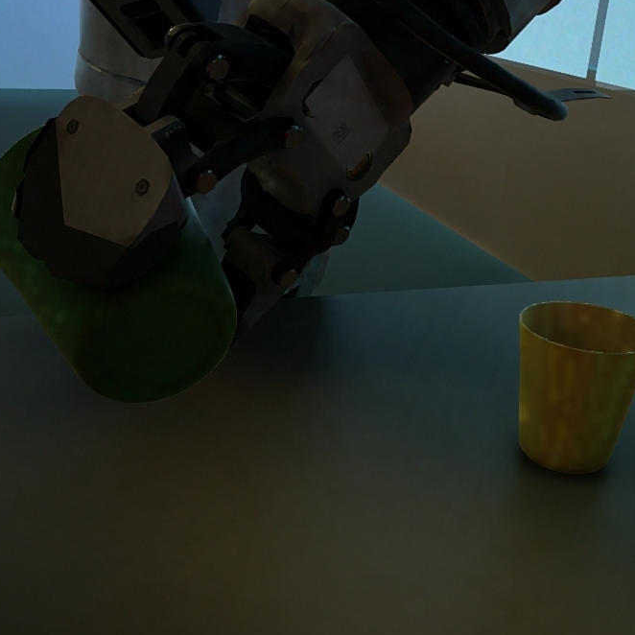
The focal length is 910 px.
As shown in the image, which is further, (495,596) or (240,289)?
(495,596)

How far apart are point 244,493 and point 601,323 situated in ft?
0.797

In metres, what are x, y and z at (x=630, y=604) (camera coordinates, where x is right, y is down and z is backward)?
(0.149, 0.136, -0.432)

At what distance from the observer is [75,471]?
507mm

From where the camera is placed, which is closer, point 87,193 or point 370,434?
point 87,193

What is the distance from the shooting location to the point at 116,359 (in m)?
0.282

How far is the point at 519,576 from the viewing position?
446mm

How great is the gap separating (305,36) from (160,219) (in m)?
0.074

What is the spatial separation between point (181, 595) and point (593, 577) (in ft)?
0.659

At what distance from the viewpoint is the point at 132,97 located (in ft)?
0.898

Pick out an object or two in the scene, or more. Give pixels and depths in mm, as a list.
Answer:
- yellow plastic cup (560, 373): 506 mm

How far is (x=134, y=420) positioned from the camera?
1.849 feet

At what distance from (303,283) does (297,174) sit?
1.977ft

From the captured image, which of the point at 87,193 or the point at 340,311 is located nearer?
the point at 87,193

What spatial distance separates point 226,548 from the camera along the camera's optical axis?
45.2 cm

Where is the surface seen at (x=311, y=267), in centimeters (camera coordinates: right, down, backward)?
(-0.6, -4.9, -88.9)

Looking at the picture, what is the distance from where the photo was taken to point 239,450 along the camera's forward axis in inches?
21.21

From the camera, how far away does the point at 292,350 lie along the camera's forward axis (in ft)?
2.215
